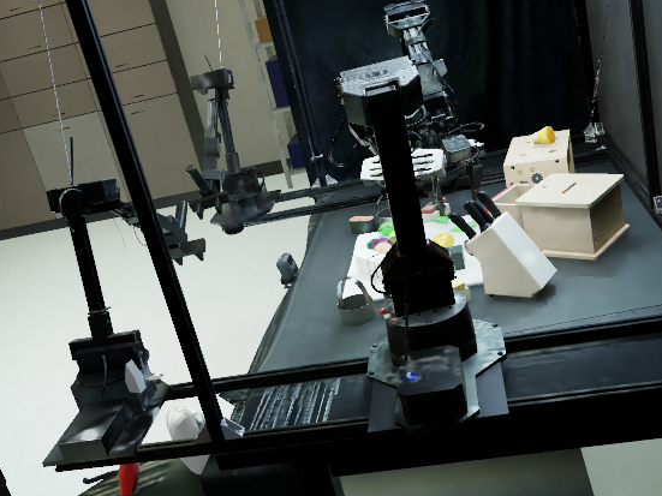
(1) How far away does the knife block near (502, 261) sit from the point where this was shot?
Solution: 1.34 m
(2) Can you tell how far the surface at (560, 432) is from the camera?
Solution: 1.09 m
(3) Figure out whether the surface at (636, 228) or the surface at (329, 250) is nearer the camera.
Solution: the surface at (636, 228)
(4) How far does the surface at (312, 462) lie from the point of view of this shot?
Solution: 1.15 m
